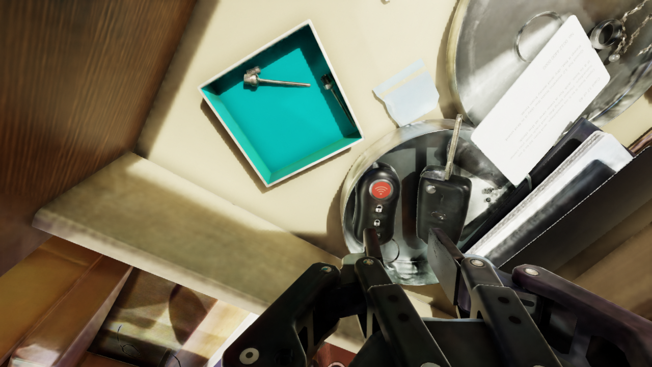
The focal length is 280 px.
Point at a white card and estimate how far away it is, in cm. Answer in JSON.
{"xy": [566, 86], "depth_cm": 16.5}
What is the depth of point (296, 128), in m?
0.179
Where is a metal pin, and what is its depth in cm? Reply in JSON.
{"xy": [248, 80], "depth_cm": 15.8}
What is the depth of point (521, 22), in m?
0.156
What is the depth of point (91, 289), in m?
0.972
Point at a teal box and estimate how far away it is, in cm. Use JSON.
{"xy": [309, 127], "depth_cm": 17.9}
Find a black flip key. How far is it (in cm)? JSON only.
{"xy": [445, 190], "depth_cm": 17.5}
